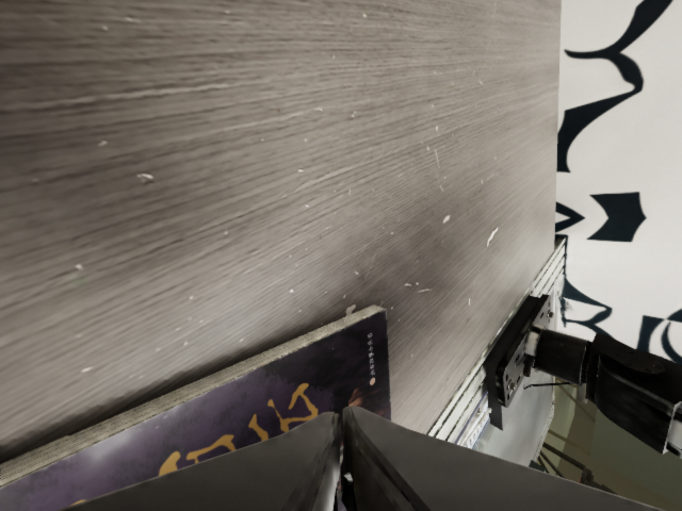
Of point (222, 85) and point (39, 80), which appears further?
point (222, 85)

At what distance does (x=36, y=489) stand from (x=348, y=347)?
0.431 ft

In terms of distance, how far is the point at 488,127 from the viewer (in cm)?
26.1

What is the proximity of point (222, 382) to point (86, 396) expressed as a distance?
4.7 cm

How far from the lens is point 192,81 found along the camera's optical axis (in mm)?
99

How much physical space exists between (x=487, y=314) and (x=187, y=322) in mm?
347

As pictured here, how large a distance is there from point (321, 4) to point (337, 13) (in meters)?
0.011

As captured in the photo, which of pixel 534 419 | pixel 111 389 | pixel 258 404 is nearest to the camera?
pixel 111 389

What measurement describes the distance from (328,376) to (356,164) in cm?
13.7

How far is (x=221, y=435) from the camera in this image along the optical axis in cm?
11.1

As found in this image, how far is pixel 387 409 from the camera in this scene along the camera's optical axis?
188mm

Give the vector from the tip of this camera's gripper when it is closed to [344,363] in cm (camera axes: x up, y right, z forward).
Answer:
(-2.2, 0.3, 9.2)

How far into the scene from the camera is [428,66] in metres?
0.189

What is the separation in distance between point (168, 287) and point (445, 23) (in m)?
0.279

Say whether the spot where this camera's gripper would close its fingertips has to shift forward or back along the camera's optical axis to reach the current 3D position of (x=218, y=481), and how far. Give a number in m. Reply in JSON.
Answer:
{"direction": "back", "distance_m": 0.044}

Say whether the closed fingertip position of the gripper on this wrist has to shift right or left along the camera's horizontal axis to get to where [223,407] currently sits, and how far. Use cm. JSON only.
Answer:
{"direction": "left", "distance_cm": 5.5}

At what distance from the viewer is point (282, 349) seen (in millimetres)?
133

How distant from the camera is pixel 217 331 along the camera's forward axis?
11.7 cm

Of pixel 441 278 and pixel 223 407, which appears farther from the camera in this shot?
pixel 441 278

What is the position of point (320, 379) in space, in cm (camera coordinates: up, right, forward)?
(-7.5, -1.3, 14.3)

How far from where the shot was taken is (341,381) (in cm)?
15.4

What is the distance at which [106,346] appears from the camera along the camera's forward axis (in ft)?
0.304

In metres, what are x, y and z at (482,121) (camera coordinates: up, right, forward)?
(0.143, 0.151, 0.251)

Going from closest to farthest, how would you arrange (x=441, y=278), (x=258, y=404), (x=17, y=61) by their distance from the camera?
(x=17, y=61), (x=258, y=404), (x=441, y=278)

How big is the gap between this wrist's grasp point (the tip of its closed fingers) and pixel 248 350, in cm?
8.2

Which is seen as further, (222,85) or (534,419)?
(534,419)

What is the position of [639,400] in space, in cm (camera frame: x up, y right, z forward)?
(-15.2, 31.2, 24.6)
